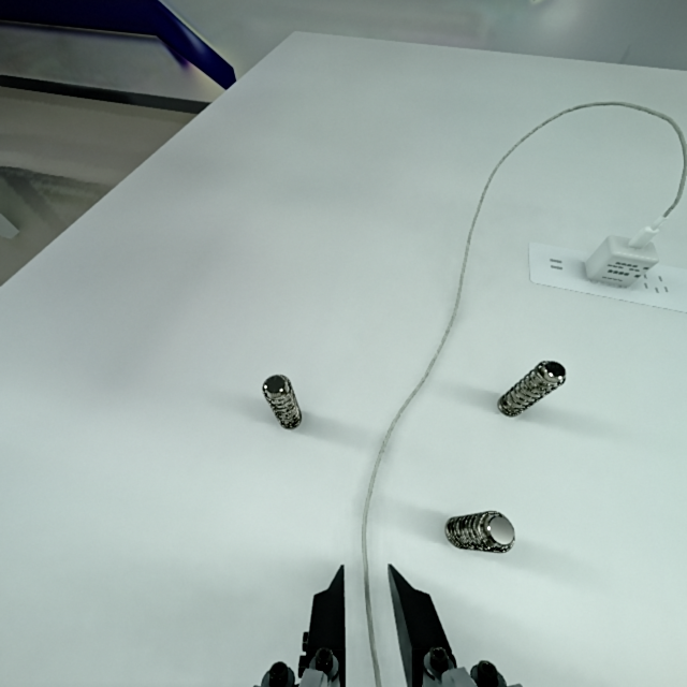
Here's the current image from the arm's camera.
Straight-line distance, the white charger plug at (615, 257) to the light grey cable at (433, 361): 0.18 m.
Measured in 3D, the distance from the spot at pixel (359, 135) to the spot at pixel (575, 69) is 0.46 m.
From the viewpoint of this photo, the white charger plug at (615, 257) is 0.26 m away.
Seen from the camera, the light grey cable at (433, 361) lies at a depth of 0.24 m.
Between the spot at pixel (575, 69) and the spot at pixel (452, 580), the more distant from the lens is the spot at pixel (575, 69).
The distance between the camera and the spot at pixel (359, 135) comes out to 0.42 m.
Weighing the spot at pixel (1, 323) against the spot at pixel (96, 426) for camera distance, the nearer is the spot at pixel (96, 426).
